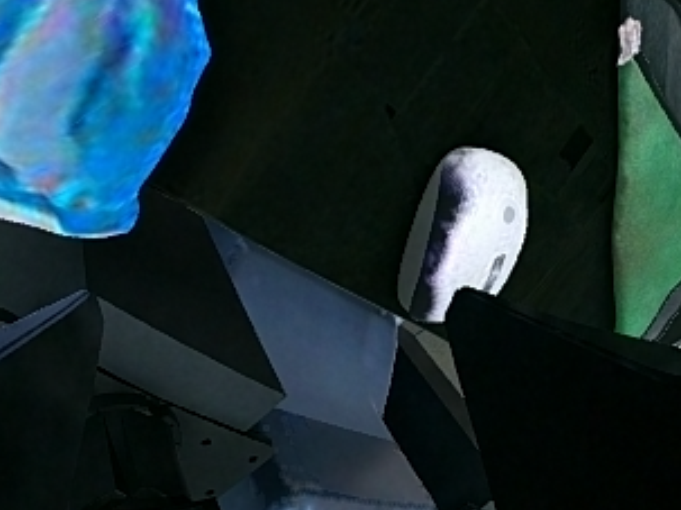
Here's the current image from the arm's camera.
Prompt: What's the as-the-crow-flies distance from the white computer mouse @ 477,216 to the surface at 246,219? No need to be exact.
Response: 4 inches

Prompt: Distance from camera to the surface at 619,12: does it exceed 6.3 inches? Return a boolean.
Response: True

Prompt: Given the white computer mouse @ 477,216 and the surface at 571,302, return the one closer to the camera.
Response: The white computer mouse @ 477,216

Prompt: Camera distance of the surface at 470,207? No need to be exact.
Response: 11 inches

